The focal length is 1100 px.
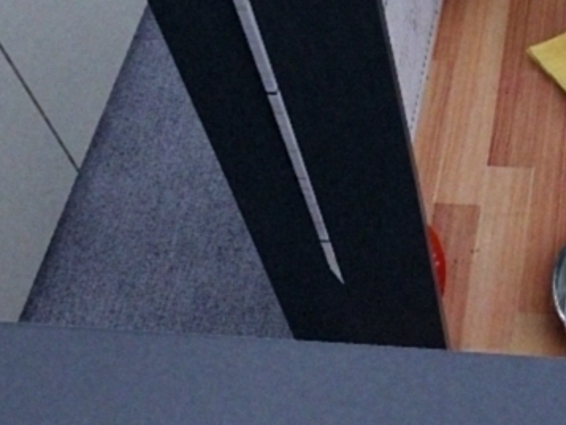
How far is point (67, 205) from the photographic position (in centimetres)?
151.4

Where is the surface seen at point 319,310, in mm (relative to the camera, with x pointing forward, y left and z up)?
(589, -20, -52)

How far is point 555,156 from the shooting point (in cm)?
68.3

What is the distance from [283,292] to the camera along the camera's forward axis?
0.580 metres

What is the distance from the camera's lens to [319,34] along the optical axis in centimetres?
42.5

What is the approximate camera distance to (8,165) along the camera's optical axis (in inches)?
52.39

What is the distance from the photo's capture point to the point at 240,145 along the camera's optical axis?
0.487 meters

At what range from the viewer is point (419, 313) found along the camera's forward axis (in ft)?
1.882

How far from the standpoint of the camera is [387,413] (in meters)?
0.344

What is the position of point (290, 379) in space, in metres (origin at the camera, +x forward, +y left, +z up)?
(0.360, -0.003, -0.054)

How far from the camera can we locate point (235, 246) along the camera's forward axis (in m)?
1.411
